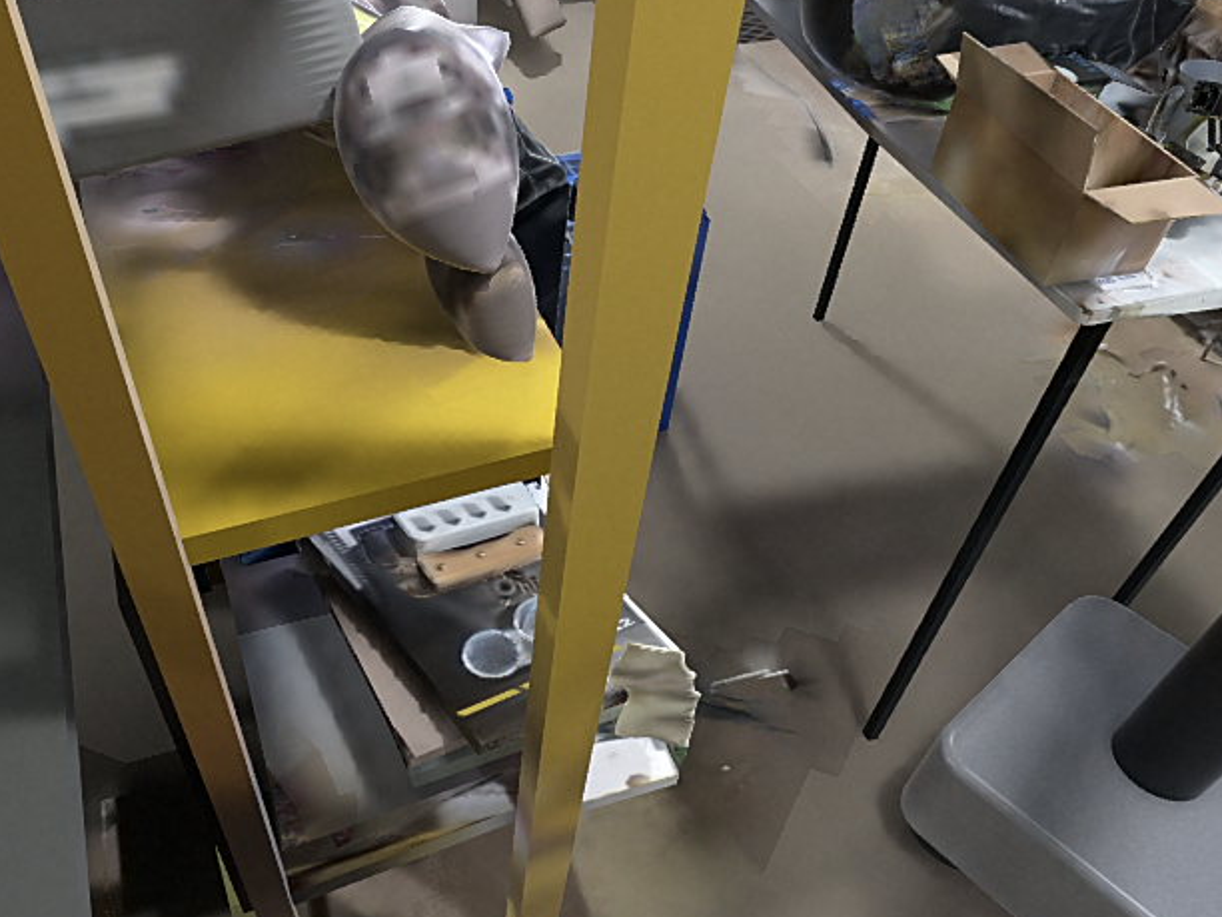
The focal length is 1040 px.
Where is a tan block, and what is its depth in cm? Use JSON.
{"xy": [506, 546], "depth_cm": 103.9}
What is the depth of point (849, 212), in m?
2.39
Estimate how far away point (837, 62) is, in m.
1.46
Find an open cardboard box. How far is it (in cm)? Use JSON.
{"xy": [1013, 146], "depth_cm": 114.2}
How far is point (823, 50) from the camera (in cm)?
148.2
